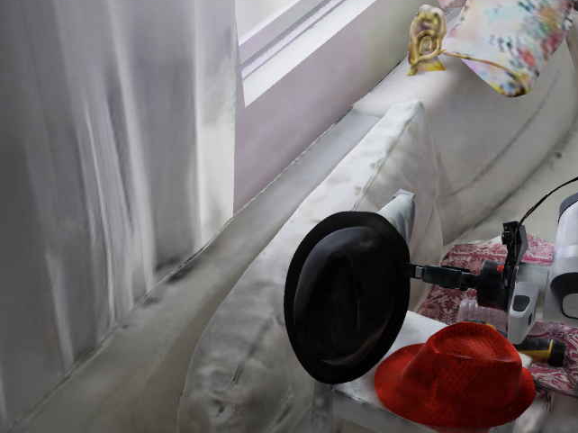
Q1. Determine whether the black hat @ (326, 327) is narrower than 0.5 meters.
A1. yes

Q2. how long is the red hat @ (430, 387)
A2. 0.22 meters

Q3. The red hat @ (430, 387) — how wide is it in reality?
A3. 0.16 meters

